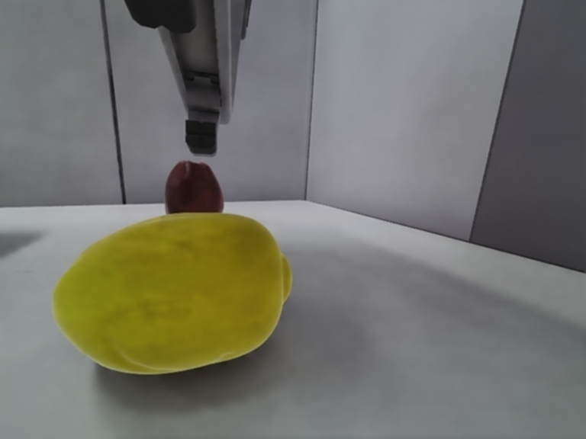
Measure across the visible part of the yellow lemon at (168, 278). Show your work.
Physical size ≈ 5.0 cm
Opposite edges: (153, 218), (191, 368)
Size in pixels = √((191 - 153)² + (368 - 218)²) = 155 px
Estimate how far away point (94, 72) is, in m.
0.369
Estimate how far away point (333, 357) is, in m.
0.097
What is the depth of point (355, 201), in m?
0.449
